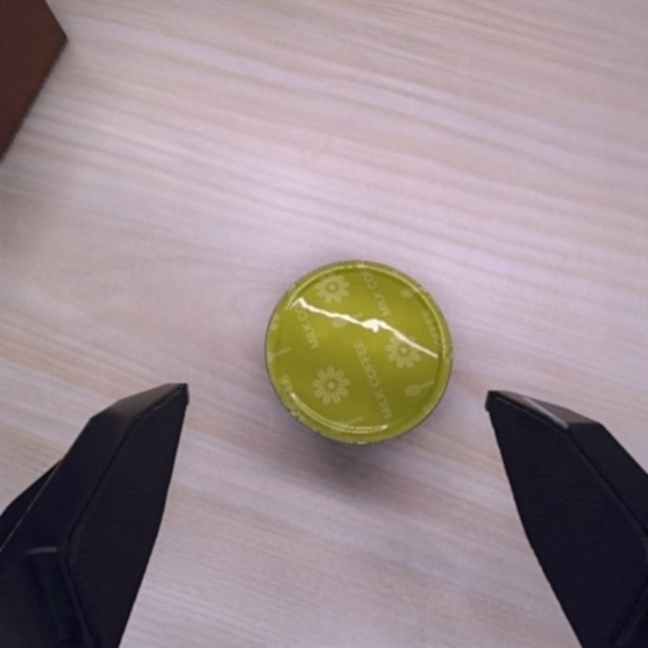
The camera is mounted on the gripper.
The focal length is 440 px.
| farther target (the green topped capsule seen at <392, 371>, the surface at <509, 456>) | the green topped capsule seen at <392, 371> |
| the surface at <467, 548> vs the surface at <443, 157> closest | the surface at <467, 548> |
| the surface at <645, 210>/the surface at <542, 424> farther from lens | the surface at <645, 210> |
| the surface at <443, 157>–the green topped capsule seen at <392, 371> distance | 11 cm |
